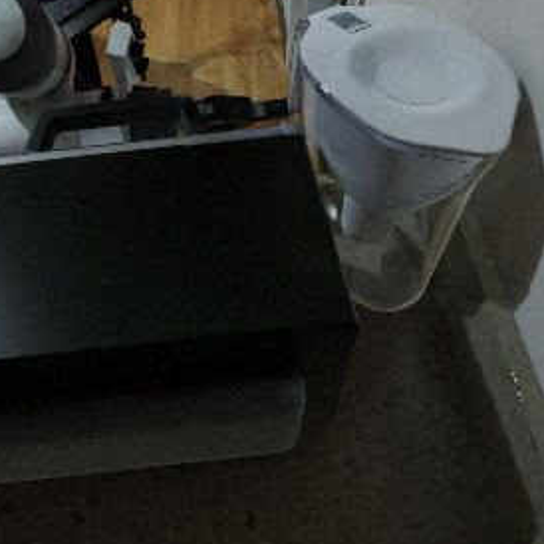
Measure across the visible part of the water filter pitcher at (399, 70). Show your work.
Physical size: about 17.9 cm
Edge pixels: (305, 33), (513, 116)
Size in the image = sqrt((513 - 305)^2 + (116 - 33)^2) = 224 px
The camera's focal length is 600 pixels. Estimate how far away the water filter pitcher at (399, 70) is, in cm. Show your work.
Distance from the camera = focal length * physical size / size in the image = 600 * 17.9 / 224 = 47.9 cm
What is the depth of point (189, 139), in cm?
51.1
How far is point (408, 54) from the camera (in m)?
0.505
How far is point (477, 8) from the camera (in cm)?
55.6
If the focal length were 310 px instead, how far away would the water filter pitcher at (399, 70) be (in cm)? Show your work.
Distance from the camera = focal length * physical size / size in the image = 310 * 17.9 / 224 = 24.8 cm
